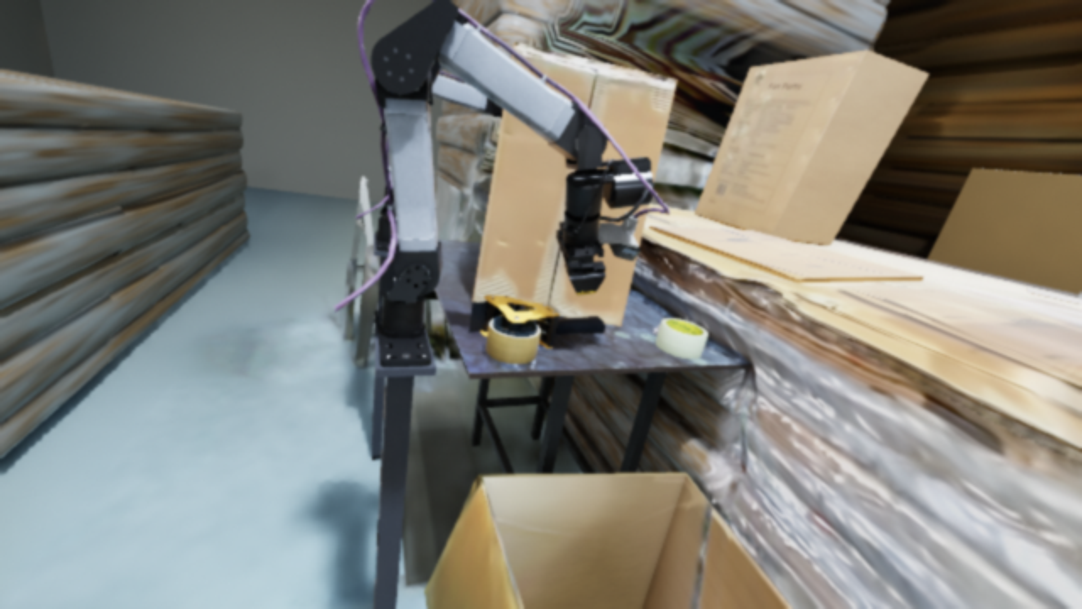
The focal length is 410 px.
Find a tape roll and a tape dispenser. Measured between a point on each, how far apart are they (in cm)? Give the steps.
Tape roll: pixel (509, 347), depth ≈ 64.9 cm
Tape dispenser: pixel (482, 315), depth ≈ 74.6 cm
Offset in the image plane ≈ 7.4 cm
Depth offset = 74.6 − 64.9 = 9.7 cm
Distance = √(offset in the image plane² + depth offset²) = √(7.4² + 9.7²) = 12.2 cm
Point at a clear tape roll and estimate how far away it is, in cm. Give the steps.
Location: (685, 340)
Opposite edges: (654, 329), (704, 346)
Size in pixels = √((704 − 654)² + (346 − 329)²) = 53 px
Actual size ≈ 11.1 cm
Distance from the camera = focal length × actual size ÷ size in pixels = 410 × 11.1 ÷ 53 = 85.9 cm
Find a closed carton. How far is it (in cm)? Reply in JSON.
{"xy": [822, 144], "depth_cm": 118.0}
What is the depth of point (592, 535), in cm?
87.2
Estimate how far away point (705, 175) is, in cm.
173.3
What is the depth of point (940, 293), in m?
0.81
